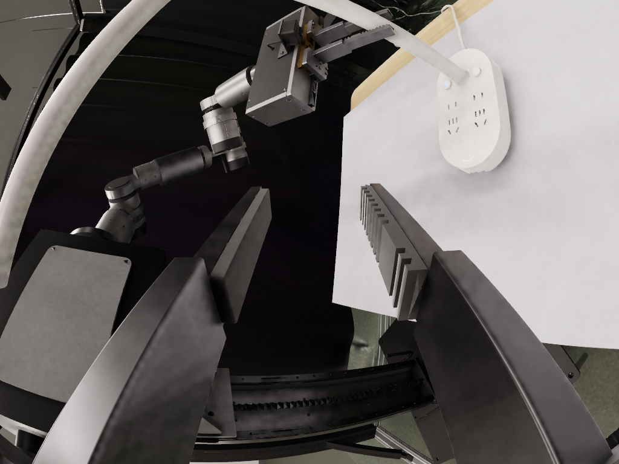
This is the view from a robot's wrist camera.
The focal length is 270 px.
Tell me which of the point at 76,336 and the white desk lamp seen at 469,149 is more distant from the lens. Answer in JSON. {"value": "white desk lamp seen at 469,149"}
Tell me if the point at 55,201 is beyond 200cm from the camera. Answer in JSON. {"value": false}
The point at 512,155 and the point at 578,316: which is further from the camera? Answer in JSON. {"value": "point at 512,155"}
